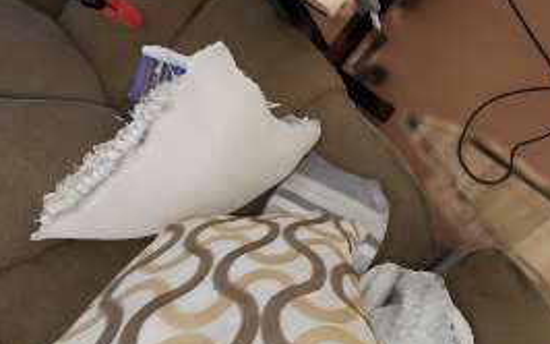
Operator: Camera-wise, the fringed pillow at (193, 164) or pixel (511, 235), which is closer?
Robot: the fringed pillow at (193, 164)
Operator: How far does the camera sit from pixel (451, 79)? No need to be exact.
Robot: 115 centimetres
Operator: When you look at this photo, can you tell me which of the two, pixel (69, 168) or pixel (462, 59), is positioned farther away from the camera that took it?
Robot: pixel (462, 59)
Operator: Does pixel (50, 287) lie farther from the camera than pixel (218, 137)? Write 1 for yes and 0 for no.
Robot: 1
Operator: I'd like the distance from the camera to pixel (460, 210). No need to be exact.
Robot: 104 centimetres
